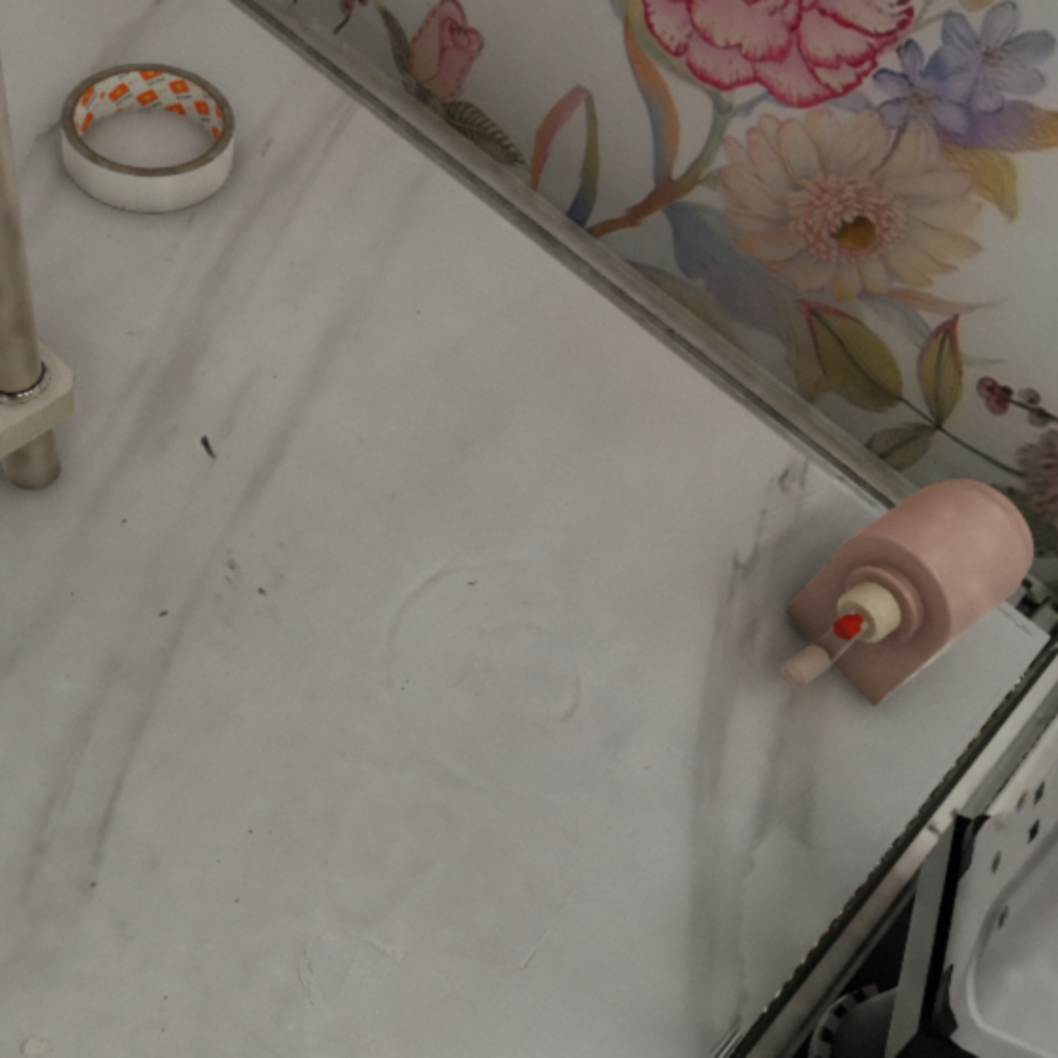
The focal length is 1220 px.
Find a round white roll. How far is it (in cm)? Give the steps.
Pixel: (143, 85)
Opposite edges: (62, 139), (232, 139)
Span in pixels = 232 − 62 = 170 px
True span ≈ 8.8 cm
Depth = focal length × true span ÷ span in pixels = 1220 × 8.8 ÷ 170 = 63.2 cm
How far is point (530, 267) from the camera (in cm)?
66.3
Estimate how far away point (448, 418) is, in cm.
59.9
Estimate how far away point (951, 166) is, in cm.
56.6
